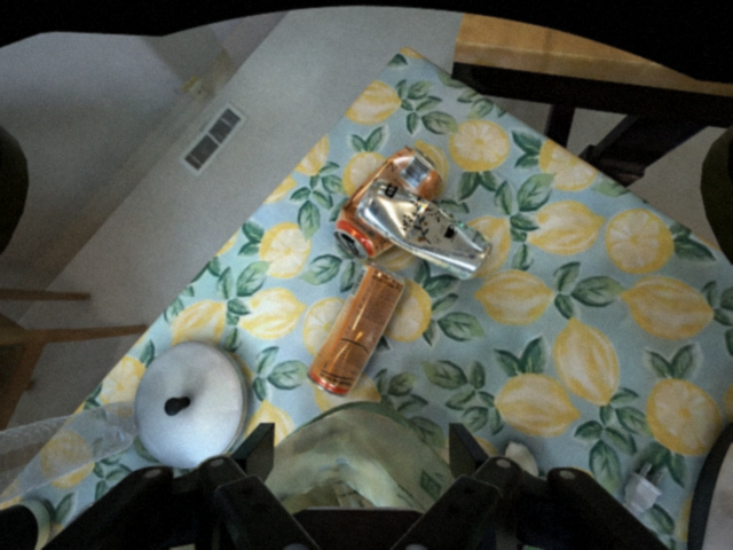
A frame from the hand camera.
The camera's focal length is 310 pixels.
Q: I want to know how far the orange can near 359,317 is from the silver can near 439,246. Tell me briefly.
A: ~118 millimetres
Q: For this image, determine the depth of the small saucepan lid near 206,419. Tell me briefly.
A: Roughly 382 millimetres.
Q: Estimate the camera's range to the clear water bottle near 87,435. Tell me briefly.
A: 343 millimetres or so.
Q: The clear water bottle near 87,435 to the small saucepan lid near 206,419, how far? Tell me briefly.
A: ~118 millimetres
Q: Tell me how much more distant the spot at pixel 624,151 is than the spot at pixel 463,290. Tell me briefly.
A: 114 millimetres farther.
